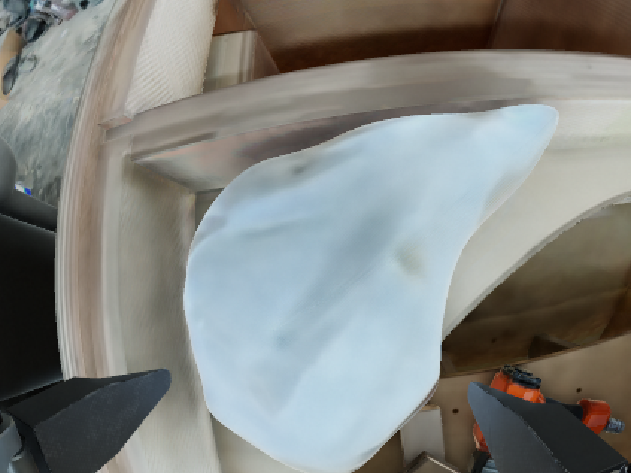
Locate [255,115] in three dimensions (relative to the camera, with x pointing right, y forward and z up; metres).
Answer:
(-0.021, 0.108, 0.041)

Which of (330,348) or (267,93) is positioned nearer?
(330,348)

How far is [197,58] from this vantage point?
0.562ft

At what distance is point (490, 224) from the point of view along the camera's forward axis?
0.439 feet

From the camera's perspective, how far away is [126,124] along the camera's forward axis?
0.406ft

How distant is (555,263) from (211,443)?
0.468m

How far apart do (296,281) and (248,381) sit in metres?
0.041

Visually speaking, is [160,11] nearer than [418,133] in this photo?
No

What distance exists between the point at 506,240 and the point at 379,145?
3.51 inches

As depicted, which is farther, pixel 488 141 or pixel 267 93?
pixel 267 93

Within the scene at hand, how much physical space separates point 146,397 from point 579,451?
0.365ft

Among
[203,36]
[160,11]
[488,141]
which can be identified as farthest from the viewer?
[203,36]

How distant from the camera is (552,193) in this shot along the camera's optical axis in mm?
128

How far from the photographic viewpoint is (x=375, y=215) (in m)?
0.079

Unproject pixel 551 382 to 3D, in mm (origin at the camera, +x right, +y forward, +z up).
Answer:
(318, 352, -215)

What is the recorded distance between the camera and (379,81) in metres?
0.099

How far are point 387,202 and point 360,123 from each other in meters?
0.041

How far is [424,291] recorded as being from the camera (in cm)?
9.1

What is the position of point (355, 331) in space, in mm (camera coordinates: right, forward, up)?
(10, 86, -25)

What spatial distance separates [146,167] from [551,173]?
18.5 centimetres

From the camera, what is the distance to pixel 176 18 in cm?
14.5

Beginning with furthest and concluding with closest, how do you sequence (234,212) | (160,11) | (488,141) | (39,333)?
(39,333)
(160,11)
(234,212)
(488,141)

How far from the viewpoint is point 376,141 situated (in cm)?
8.1
